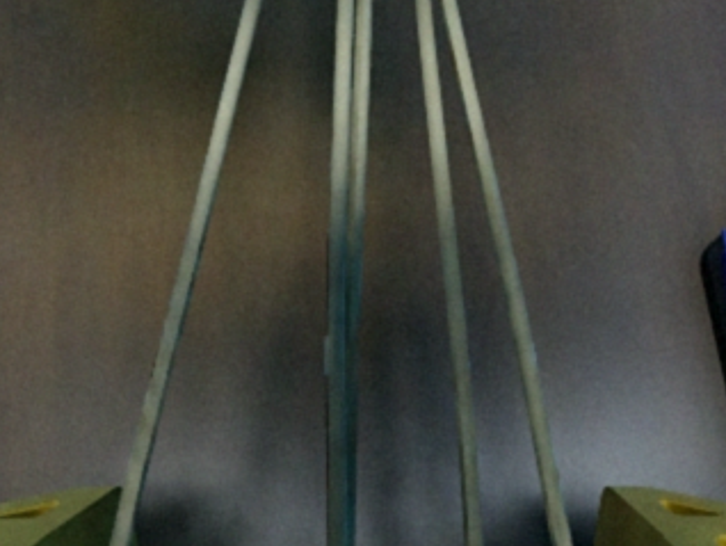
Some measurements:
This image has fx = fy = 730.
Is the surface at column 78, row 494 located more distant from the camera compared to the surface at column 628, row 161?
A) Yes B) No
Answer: B
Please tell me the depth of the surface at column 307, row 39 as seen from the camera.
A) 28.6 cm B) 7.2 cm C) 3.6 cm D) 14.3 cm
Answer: D
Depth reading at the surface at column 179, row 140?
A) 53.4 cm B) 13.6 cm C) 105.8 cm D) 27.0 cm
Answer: B
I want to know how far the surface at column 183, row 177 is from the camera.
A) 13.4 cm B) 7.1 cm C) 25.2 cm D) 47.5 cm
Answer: A
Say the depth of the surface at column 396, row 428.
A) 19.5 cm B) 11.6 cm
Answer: B
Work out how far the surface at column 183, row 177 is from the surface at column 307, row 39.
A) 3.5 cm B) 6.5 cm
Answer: A
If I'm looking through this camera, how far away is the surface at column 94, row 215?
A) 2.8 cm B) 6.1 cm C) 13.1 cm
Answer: C
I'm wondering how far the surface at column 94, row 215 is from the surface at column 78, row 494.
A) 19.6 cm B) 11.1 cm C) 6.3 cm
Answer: C
